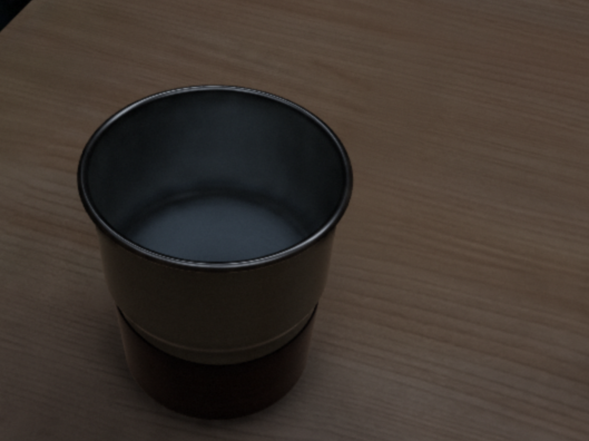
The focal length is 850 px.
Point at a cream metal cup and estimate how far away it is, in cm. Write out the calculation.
Location: (173, 172)
Edge pixels: (188, 86), (278, 401)
Apparent size = √((278 − 188)² + (401 − 86)²) = 328 px
Physical size ≈ 10.5 cm
Distance from the camera = focal length × physical size ÷ apparent size = 850 × 10.5 ÷ 328 = 27.2 cm
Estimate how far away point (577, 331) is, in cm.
32.0
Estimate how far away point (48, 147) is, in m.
0.37
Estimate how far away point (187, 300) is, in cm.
23.2
